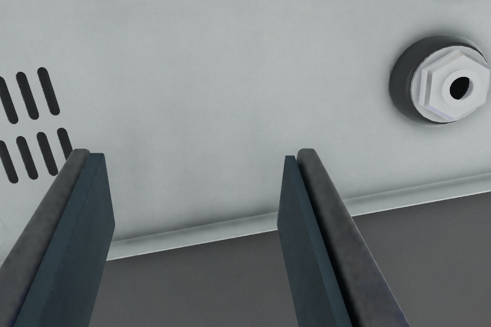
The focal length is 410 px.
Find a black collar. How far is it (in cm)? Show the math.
Pixel: (437, 66)
Edges: (417, 41), (460, 119)
Size in the image = sqrt((460 - 417)^2 + (119 - 41)^2) = 89 px
True size: about 2.8 cm
Depth = focal length * true size / size in the image = 410 * 2.8 / 89 = 12.9 cm
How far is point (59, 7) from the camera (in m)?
0.129
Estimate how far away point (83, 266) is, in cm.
7.3
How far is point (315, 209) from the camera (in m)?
0.074
